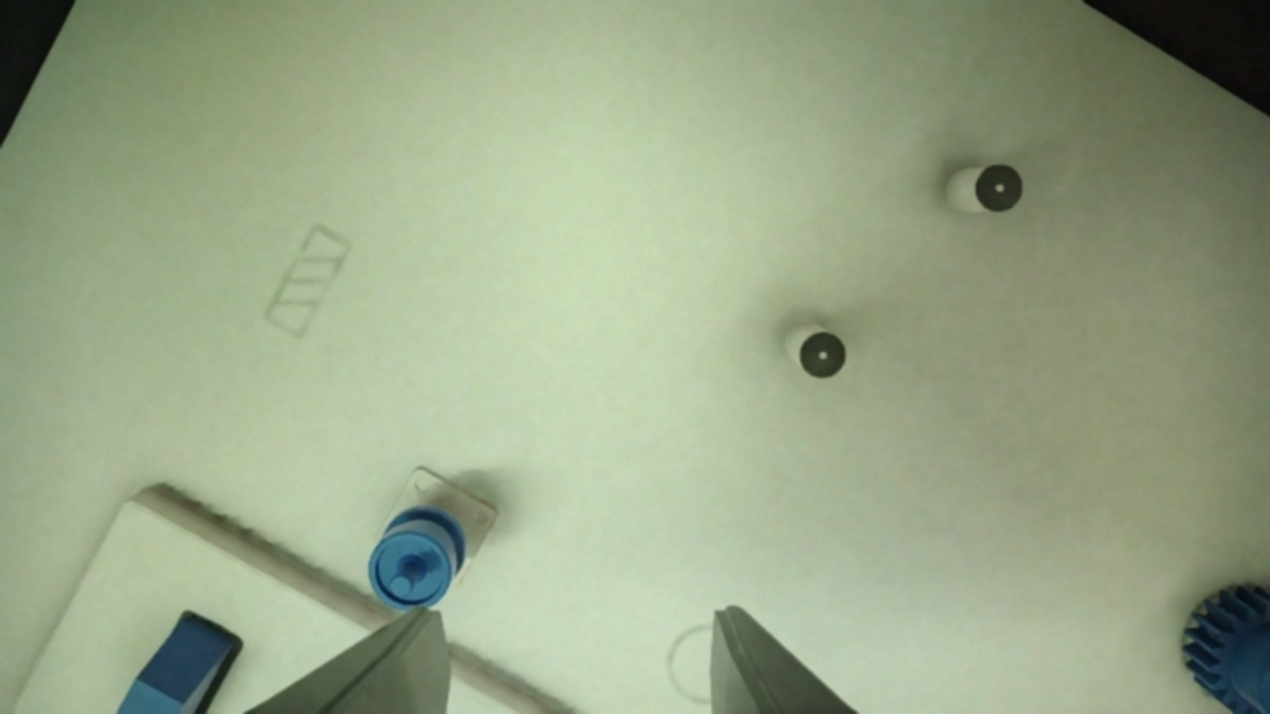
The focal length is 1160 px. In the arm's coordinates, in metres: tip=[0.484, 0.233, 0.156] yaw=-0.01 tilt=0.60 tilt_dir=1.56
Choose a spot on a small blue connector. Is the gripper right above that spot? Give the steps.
Small blue connector: at (204, 648)
Spot straight below the gripper: (603, 451)
Error right in the image ≈ -0.070 m
Error up in the image ≈ -0.033 m
Image right, in the arm's axes = (cos(yaw), sin(yaw)) = (cos(-0.01), sin(-0.01)) = (1.000, -0.010)
Image up, in the arm's axes = (-sin(yaw), cos(yaw)) = (0.010, 1.000)
Move = error right * image right + error up * image up = -0.070 * (1.000, -0.010) + (-0.033) * (0.010, 1.000) = (-0.070, -0.032) m
New position = tip + move = (0.484, 0.233) + (-0.070, -0.032) = (0.414, 0.201) m
Distance to move = sqrt((-0.070)^2 + (-0.032)^2) = 0.077 m
Lined up (within 0.02 m)? 0.077 >= 0.02, so no
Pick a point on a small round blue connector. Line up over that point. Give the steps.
Small round blue connector: at (409, 557)
Spot straight below the gripper: (603, 451)
Error right in the image ≈ -0.031 m
Error up in the image ≈ -0.012 m
Image right, in the arm's axes = (cos(yaw), sin(yaw)) = (cos(-0.01), sin(-0.01)) = (1.000, -0.010)
Image up, in the arm's axes = (-sin(yaw), cos(yaw)) = (0.010, 1.000)
Move = error right * image right + error up * image up = -0.031 * (1.000, -0.010) + (-0.012) * (0.010, 1.000) = (-0.031, -0.012) m
New position = tip + move = (0.484, 0.233) + (-0.031, -0.012) = (0.453, 0.221) m
Distance to move = sqrt((-0.031)^2 + (-0.012)^2) = 0.033 m
Lined up to begin with (within 0.02 m)? 0.033 >= 0.02, so no
